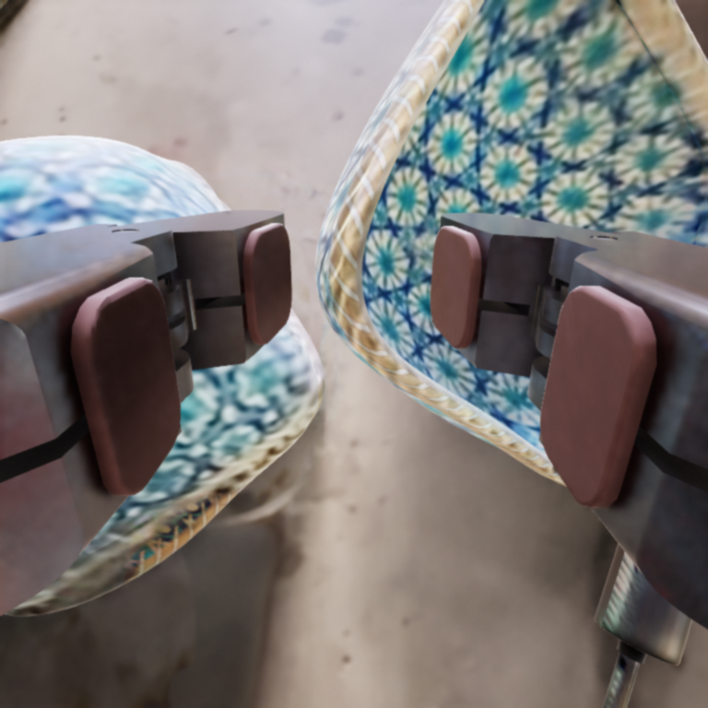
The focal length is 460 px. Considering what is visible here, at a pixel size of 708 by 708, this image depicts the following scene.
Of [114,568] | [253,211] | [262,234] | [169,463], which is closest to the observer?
[262,234]

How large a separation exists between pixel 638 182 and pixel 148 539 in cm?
35.6

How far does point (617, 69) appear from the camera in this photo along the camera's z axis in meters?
0.24

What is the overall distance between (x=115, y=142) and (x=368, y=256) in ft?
0.49

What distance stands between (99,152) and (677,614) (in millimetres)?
353

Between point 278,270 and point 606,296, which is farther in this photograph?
point 278,270

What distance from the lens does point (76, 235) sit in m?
0.08

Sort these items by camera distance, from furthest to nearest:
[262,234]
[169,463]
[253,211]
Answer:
1. [169,463]
2. [253,211]
3. [262,234]

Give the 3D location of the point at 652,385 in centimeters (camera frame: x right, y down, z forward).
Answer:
(3.5, 0.4, 5.4)

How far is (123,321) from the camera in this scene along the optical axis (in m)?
0.06

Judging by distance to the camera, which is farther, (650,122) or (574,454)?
(650,122)

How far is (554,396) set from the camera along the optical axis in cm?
7.4

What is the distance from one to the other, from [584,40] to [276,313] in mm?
233

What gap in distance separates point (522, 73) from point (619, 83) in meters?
0.05

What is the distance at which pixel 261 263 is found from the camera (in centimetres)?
11.4

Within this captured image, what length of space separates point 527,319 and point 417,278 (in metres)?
0.21

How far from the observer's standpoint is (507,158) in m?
0.30

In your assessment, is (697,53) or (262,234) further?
(697,53)

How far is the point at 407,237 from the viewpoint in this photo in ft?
0.99

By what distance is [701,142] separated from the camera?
25.5 cm

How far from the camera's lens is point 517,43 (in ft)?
0.81

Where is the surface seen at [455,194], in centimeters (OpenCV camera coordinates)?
(6.9, -10.8, 31.1)

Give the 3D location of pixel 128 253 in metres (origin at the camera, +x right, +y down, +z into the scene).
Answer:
(-0.034, -0.015, 0.070)
